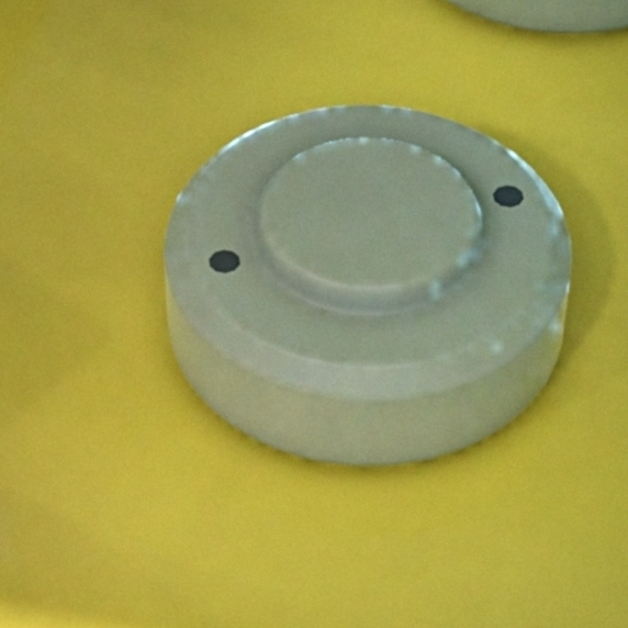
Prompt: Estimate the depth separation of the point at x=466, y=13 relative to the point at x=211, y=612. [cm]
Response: ~13.1 centimetres.

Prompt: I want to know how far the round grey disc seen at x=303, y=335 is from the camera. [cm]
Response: ~52.2 centimetres.

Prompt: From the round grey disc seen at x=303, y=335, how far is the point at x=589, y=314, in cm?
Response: ~8.0 centimetres.

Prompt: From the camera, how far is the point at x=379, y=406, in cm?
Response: ~51.8 centimetres.

